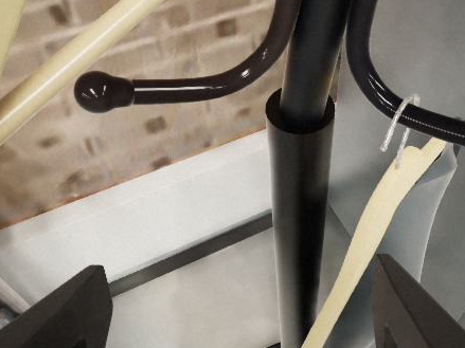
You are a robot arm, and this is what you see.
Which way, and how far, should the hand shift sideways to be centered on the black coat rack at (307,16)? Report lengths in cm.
2 centimeters right
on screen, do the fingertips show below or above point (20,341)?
above
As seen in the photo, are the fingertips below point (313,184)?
yes
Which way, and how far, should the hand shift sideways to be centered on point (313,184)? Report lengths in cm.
3 centimeters right
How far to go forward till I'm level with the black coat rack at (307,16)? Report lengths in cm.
19 centimeters
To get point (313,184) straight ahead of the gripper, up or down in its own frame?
down
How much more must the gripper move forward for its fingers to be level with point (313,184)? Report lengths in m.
0.24 meters
